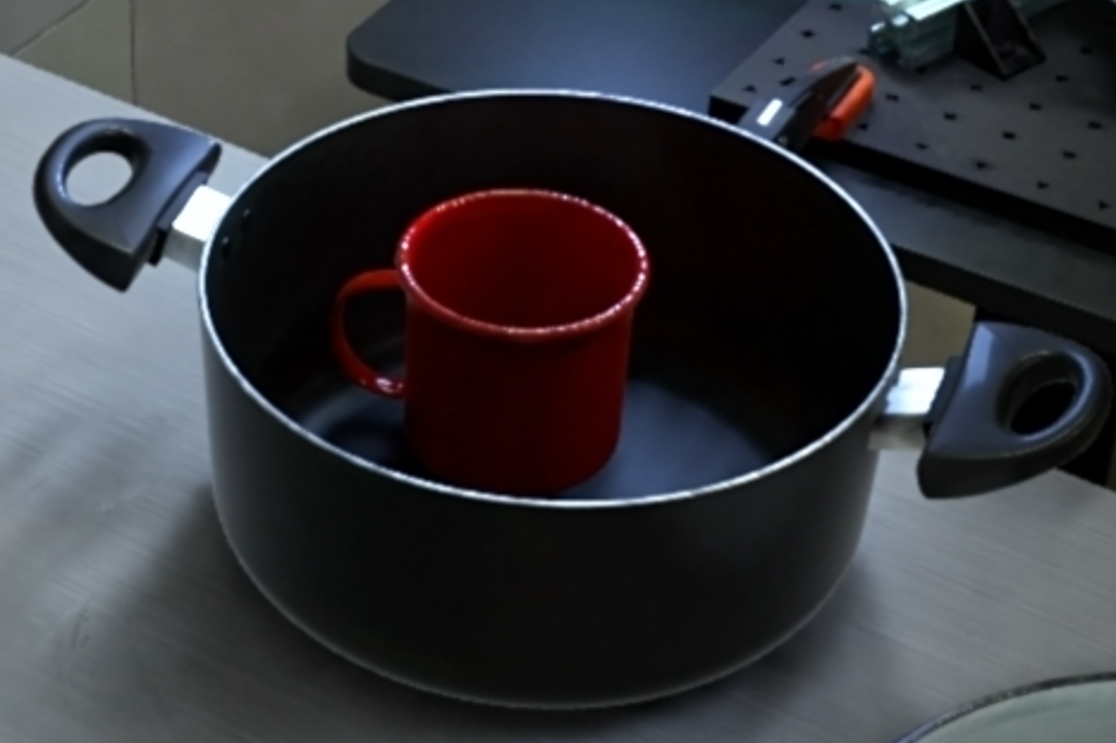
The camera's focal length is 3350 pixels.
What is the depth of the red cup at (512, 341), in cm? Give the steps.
Actual size ~ 11.2 cm
Opposite edges: (332, 309), (628, 363)
Size in the image = sqrt((628 - 332)**2 + (363 - 309)**2) = 301 px
Depth = focal length * actual size / size in the image = 3350 * 11.2 / 301 = 124.7 cm
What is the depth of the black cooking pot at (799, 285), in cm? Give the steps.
Actual size ~ 29.8 cm
Opposite edges: (208, 422), (1101, 359)
Size in the image = sqrt((1101 - 208)**2 + (422 - 359)**2) = 895 px
Depth = focal length * actual size / size in the image = 3350 * 29.8 / 895 = 111.5 cm
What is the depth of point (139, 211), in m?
1.183
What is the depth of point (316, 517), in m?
1.105
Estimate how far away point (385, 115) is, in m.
1.235
